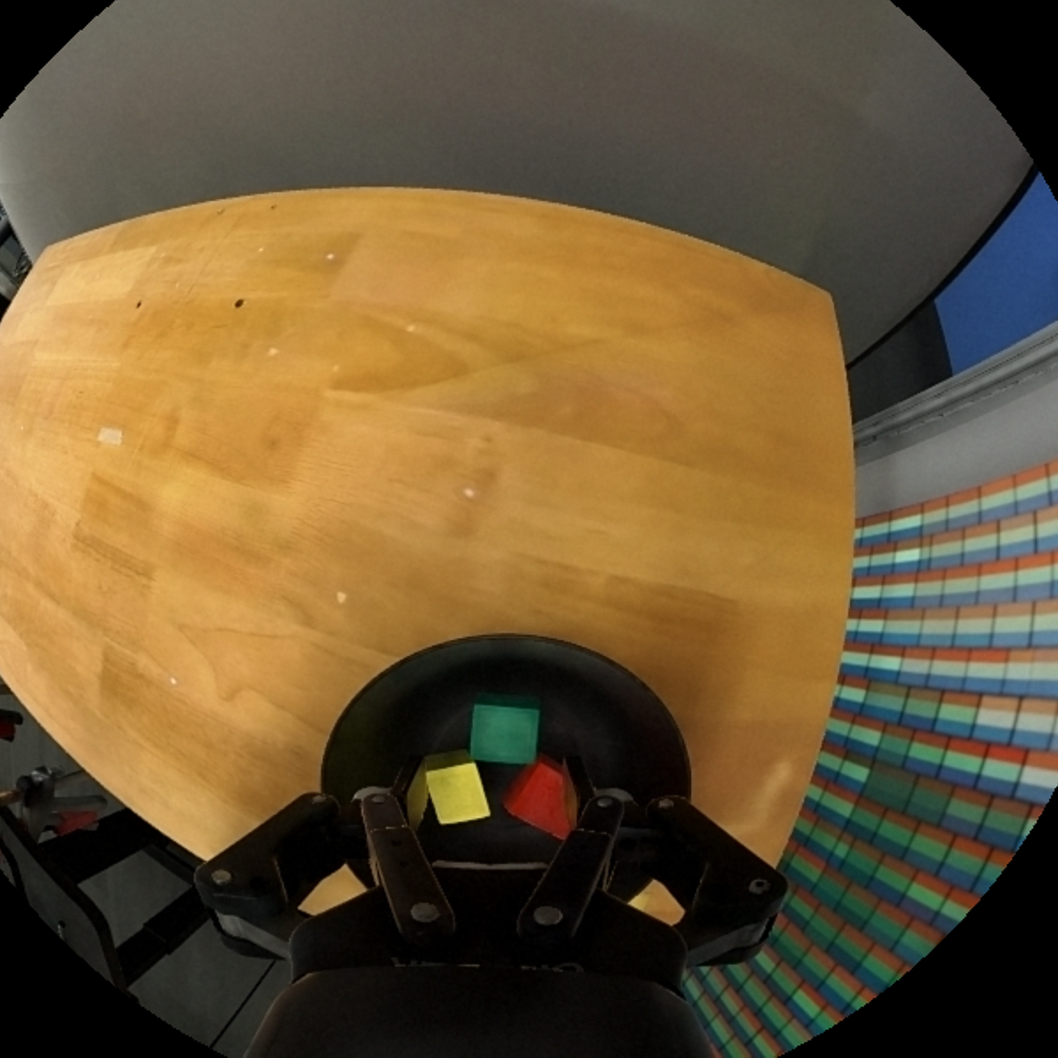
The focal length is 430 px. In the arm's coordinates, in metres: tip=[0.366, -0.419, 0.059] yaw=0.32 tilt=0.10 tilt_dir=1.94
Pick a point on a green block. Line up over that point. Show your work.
Green block: pixel (517, 722)
Where the gripper would land: (496, 743)
Gap right in the picture ≈ 0.010 m
Gap up in the picture ≈ 0.012 m
Picture right, in the arm's axes = (cos(yaw), sin(yaw)) = (cos(0.32), sin(0.32)) = (0.949, 0.315)
Picture up, in the arm's axes = (-sin(yaw), cos(yaw)) = (-0.315, 0.949)
Move = gap right × picture right + gap up × picture up = 0.010 × (0.949, 0.315) + 0.012 × (-0.315, 0.949) = (0.006, 0.015) m
Target = tip + move = (0.366, -0.419) + (0.006, 0.015) = (0.372, -0.404) m
Length of the move = √(0.006² + 0.015²) = 0.016 m
Lined up to begin with (within 0.02 m)? 0.016 < 0.02, so yes
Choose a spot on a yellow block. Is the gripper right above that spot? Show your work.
Yellow block: pixel (448, 783)
Where the gripper would land: (496, 743)
Gap right in the picture ≈ -0.024 m
Gap up in the picture ≈ -0.022 m
Picture right, in the arm's axes = (cos(yaw), sin(yaw)) = (cos(0.32), sin(0.32)) = (0.949, 0.315)
Picture up, in the arm's axes = (-sin(yaw), cos(yaw)) = (-0.315, 0.949)
Move = gap right × picture right + gap up × picture up = -0.024 × (0.949, 0.315) + (-0.022) × (-0.315, 0.949) = (-0.016, -0.028) m
Target = tip + move = (0.366, -0.419) + (-0.016, -0.028) = (0.350, -0.447) m
Length of the move = √((-0.016)² + (-0.028)²) = 0.032 m
Lined up (within 0.02 m)? 0.032 ≥ 0.02, so no
